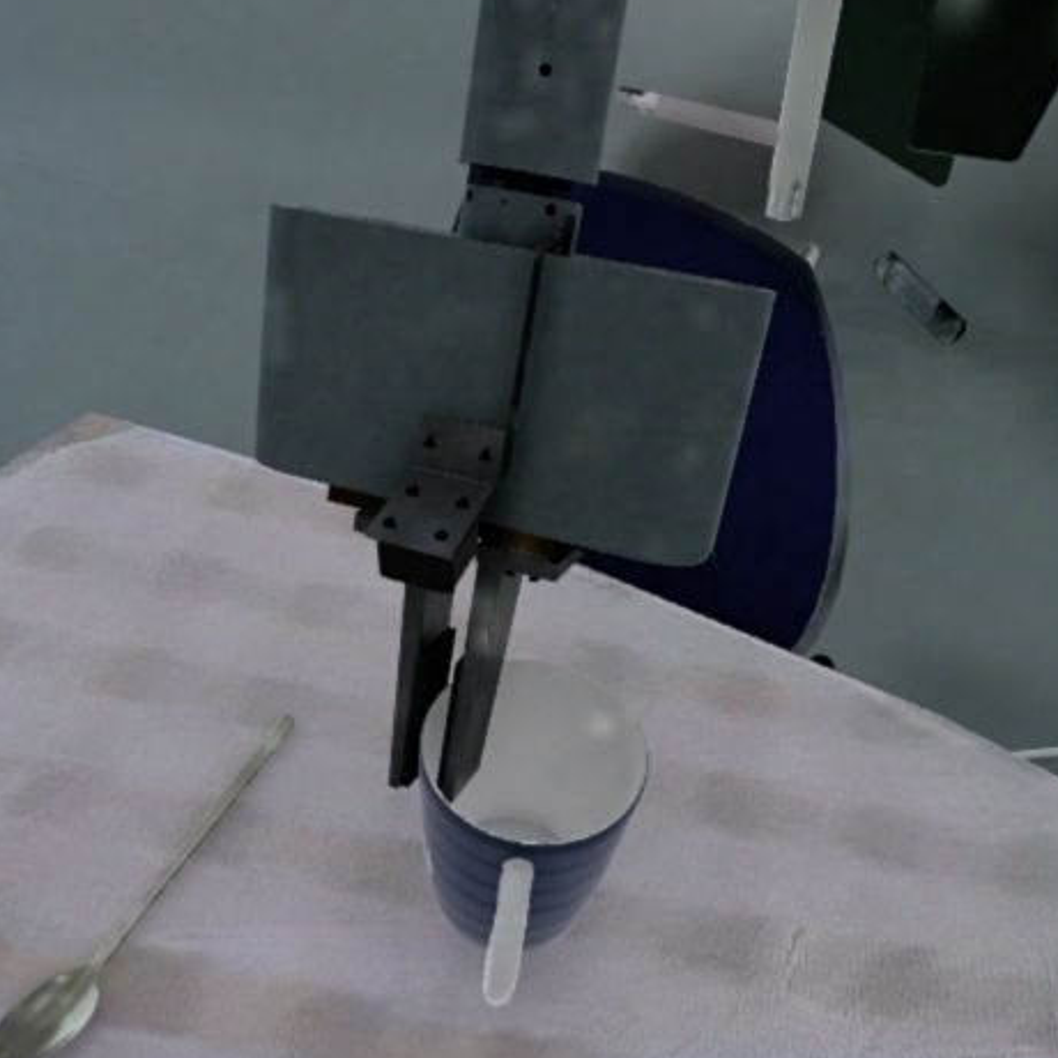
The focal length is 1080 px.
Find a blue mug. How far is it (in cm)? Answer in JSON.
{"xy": [550, 718], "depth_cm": 41.1}
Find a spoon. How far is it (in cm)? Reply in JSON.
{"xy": [31, 1029], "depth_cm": 38.6}
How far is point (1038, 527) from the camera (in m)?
1.98
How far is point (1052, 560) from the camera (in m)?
1.92
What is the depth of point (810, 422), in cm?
76.4
